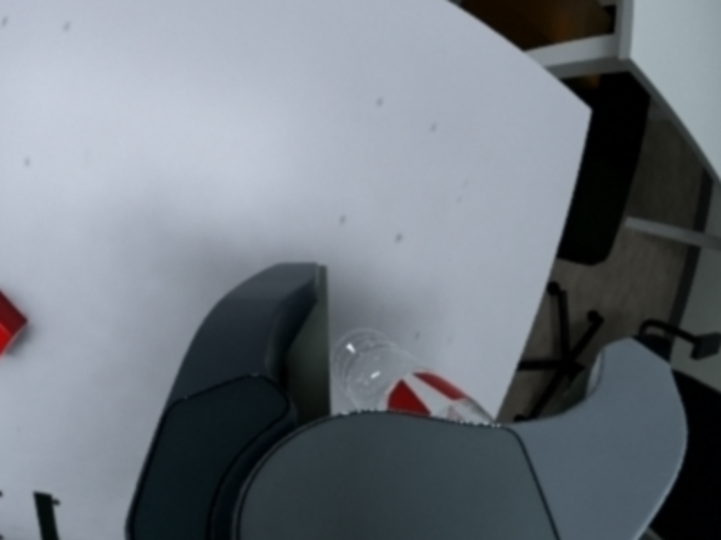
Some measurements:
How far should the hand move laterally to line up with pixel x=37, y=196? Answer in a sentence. I'd say 233 millimetres left.
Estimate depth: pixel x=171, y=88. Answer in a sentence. The depth is 260 millimetres.
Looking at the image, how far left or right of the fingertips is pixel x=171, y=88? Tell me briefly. 128 millimetres left, more or less.
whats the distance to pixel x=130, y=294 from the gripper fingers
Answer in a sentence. Distance is 230 millimetres.
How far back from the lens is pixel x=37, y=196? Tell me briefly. About 246 millimetres.
